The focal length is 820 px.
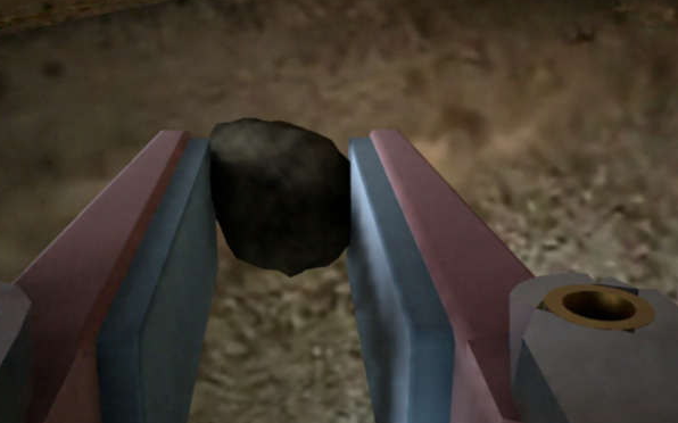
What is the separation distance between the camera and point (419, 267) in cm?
6.7

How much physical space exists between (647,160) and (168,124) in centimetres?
16.9

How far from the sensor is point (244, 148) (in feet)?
0.336

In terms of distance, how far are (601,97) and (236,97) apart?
0.129 meters

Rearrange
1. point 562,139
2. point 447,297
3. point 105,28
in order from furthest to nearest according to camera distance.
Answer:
point 562,139 > point 105,28 > point 447,297

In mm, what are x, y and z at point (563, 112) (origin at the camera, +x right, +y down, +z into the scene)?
(79, -35, 290)

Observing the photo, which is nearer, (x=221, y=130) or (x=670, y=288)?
(x=221, y=130)

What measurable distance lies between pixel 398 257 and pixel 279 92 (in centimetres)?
20.2

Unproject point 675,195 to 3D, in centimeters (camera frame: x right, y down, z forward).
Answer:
(12.1, -0.6, 29.6)

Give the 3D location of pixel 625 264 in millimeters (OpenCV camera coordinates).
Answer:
(101, 19, 291)

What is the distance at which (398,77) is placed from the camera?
0.898 feet

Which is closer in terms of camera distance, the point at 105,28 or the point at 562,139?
the point at 105,28

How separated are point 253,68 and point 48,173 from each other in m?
0.072

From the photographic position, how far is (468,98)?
0.281 meters

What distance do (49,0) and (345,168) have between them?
16.6cm

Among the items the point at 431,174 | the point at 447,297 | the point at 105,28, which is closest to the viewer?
the point at 447,297

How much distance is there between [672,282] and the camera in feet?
0.963

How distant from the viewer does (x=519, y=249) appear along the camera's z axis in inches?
11.25

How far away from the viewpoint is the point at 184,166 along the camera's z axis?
96 mm

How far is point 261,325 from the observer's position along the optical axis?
0.268 m

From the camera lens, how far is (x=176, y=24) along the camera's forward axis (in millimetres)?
255

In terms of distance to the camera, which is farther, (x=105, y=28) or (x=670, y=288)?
(x=670, y=288)

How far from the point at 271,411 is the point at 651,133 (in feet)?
0.543
